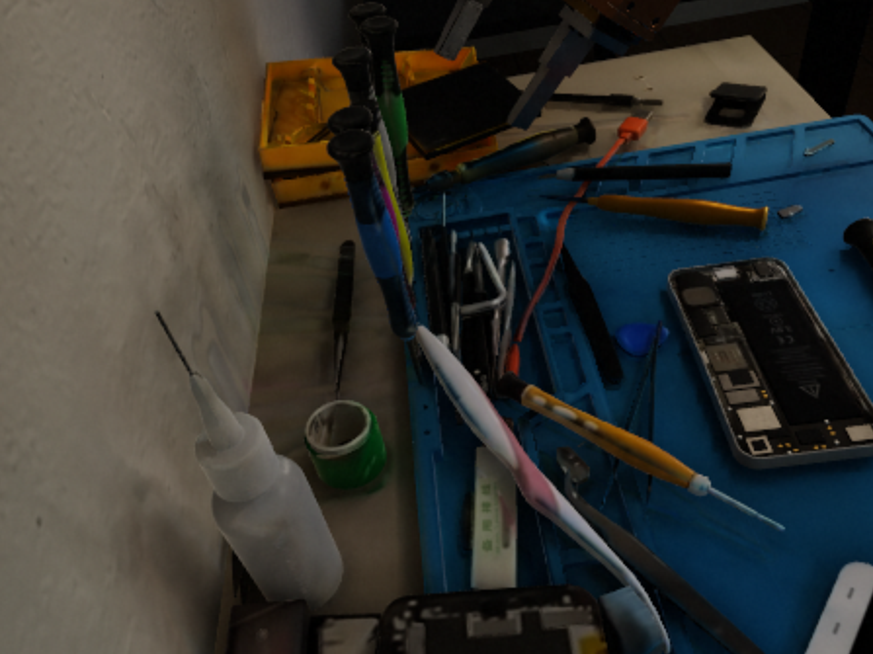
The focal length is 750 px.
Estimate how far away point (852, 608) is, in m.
0.254
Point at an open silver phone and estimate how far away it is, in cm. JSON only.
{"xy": [782, 383], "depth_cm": 32.7}
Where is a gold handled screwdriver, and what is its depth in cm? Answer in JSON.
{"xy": [735, 215], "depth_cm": 40.7}
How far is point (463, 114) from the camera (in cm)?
48.3
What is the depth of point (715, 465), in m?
0.310
